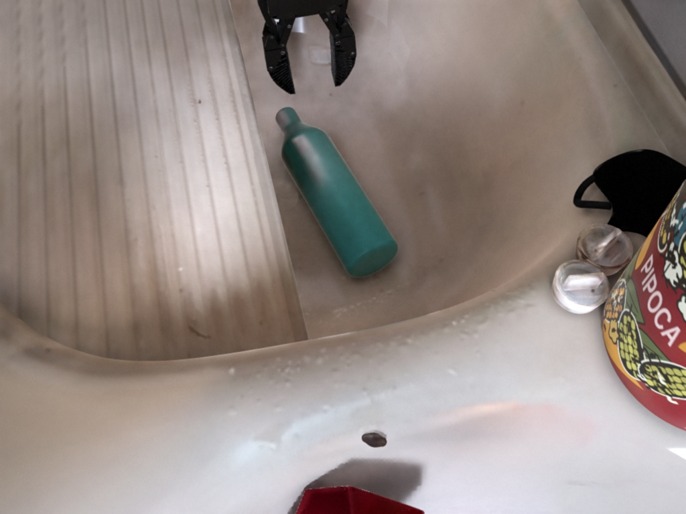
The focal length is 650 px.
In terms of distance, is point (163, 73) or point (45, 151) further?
point (163, 73)

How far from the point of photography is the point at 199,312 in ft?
1.629

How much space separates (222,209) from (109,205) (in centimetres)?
9.1

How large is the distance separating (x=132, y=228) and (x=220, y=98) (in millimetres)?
178

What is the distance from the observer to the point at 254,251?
1.785 ft

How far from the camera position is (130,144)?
0.555 meters

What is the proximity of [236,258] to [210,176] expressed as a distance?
0.279ft

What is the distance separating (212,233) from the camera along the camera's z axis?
0.539 metres

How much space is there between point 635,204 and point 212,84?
0.396 metres

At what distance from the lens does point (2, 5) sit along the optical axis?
0.596 meters

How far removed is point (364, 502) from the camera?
0.392 m

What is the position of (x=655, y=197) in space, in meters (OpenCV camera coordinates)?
(0.235, -0.045, 0.489)

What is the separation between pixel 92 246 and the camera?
0.495 meters

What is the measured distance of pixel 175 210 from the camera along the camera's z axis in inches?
21.14

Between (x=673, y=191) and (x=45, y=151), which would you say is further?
(x=45, y=151)

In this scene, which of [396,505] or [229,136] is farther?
[229,136]

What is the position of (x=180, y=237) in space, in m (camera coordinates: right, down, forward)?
(-0.131, -0.015, 0.525)

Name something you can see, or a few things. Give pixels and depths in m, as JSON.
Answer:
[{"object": "clear cap", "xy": [569, 289], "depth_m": 0.446}, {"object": "green bottle", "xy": [315, 168], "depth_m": 0.736}]
